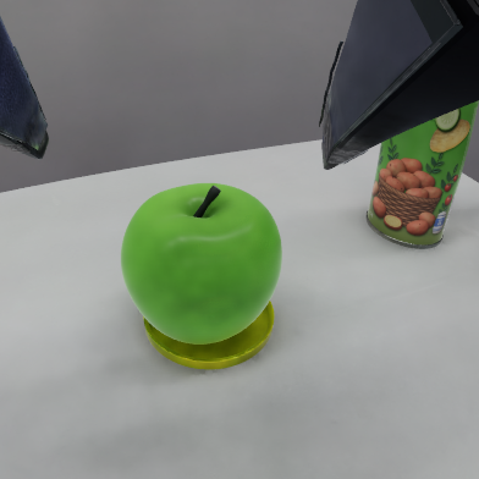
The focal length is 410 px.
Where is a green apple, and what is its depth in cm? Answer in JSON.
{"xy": [203, 279], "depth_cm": 16.9}
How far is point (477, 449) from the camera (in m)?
0.153
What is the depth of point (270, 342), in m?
0.217
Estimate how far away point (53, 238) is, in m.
0.306
